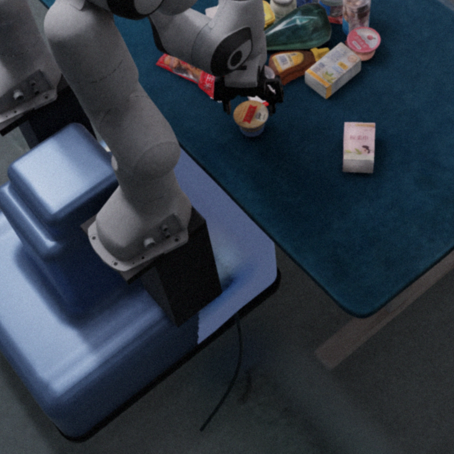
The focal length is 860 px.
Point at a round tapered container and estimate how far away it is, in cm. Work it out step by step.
Location: (254, 121)
Opposite edges: (242, 102), (262, 131)
Apparent span = sqrt((262 - 242)^2 + (131 - 102)^2) = 35 px
Actual span ≈ 7.8 cm
Depth = focal length * actual span / apparent span = 860 * 7.8 / 35 = 191.7 cm
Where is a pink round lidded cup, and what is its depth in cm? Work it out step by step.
Location: (358, 39)
Opposite edges: (352, 29), (374, 51)
Apparent span = sqrt((374 - 352)^2 + (51 - 29)^2) = 31 px
Actual span ≈ 7.3 cm
Depth = focal length * actual span / apparent span = 860 * 7.3 / 31 = 202.5 cm
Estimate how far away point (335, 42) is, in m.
2.011
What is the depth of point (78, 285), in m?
2.037
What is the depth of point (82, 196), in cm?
186.2
